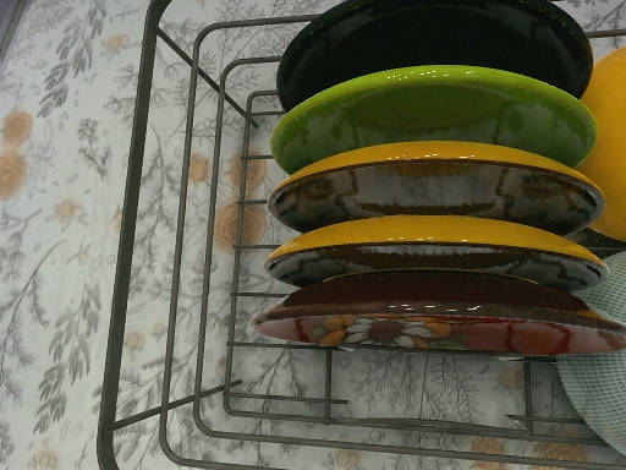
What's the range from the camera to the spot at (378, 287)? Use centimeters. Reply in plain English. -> 16.3 centimetres or so.
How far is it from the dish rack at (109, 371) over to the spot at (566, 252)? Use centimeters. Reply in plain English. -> ~18.9 centimetres
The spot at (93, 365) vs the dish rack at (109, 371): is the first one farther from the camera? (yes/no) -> yes
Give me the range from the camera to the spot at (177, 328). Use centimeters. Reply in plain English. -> Maybe 33.6 centimetres.
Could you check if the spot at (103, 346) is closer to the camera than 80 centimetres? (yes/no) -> yes
